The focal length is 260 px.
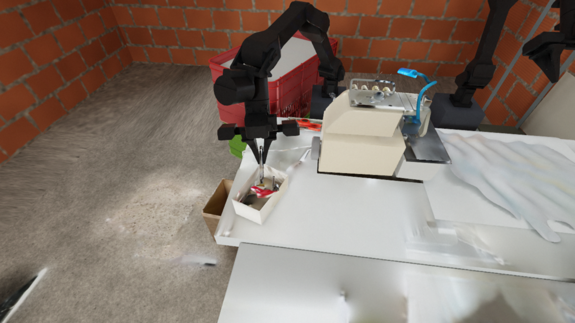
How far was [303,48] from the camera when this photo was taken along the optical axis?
4.239 feet

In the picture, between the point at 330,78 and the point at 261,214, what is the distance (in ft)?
2.039

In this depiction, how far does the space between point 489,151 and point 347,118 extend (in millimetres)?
493

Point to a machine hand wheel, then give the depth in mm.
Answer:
[316,139], 688 mm

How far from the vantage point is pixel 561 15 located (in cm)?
57.5

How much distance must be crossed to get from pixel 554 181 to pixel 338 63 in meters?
0.703

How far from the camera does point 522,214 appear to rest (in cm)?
63.2

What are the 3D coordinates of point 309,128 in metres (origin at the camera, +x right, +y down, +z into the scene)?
(0.072, -0.109, 0.855)

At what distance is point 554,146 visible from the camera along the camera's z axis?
0.814 m

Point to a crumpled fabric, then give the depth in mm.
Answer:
(504, 181), 690 mm

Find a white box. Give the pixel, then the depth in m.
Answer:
(252,195), 0.649 m

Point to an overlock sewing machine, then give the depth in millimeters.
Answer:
(372, 133), 655 millimeters

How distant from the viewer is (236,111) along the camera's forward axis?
117.3 centimetres

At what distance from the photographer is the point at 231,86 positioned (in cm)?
48.8

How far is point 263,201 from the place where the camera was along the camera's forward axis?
62.6 centimetres

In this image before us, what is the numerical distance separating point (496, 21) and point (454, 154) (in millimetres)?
465

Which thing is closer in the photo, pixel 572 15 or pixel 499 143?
pixel 572 15

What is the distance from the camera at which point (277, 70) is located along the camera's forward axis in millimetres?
1108

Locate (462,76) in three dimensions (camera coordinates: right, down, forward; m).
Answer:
(0.622, -0.304, 0.920)

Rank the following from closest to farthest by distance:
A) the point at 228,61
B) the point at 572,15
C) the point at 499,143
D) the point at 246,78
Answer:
the point at 246,78, the point at 572,15, the point at 499,143, the point at 228,61
